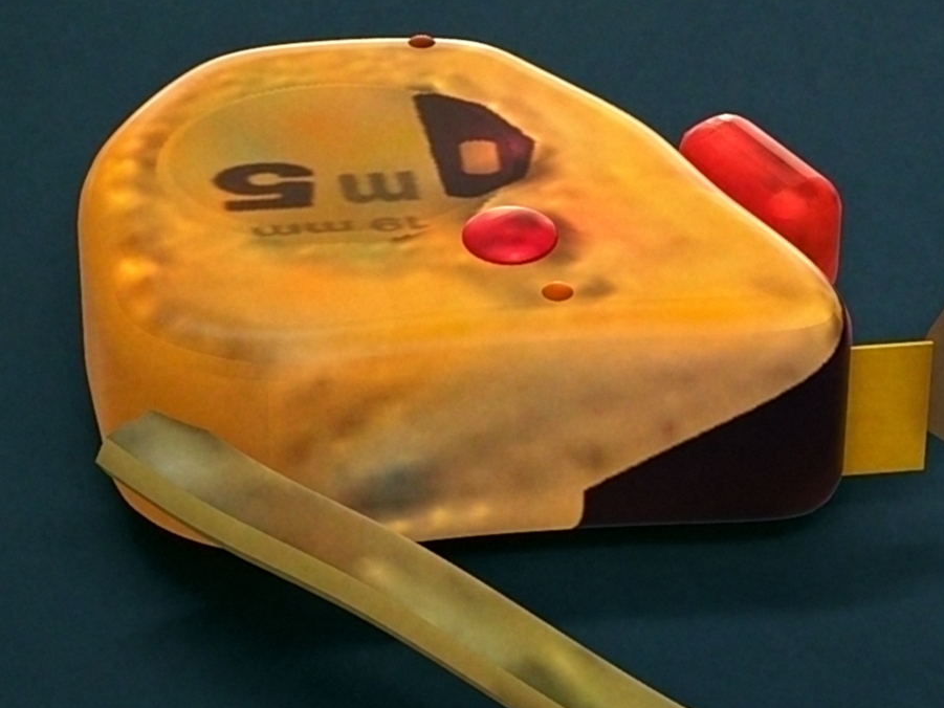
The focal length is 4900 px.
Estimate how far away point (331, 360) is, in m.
0.529
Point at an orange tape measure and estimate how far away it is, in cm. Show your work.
Pixel: (333, 338)
Edge pixels: (110, 137), (805, 514)
Size in the image = sqrt((805 - 110)^2 + (514 - 137)^2) = 791 px
Physical size ≈ 9.0 cm
Depth = focal length * physical size / size in the image = 4900 * 9.0 / 791 = 55.8 cm
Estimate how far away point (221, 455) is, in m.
0.529
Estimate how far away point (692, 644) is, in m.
0.542
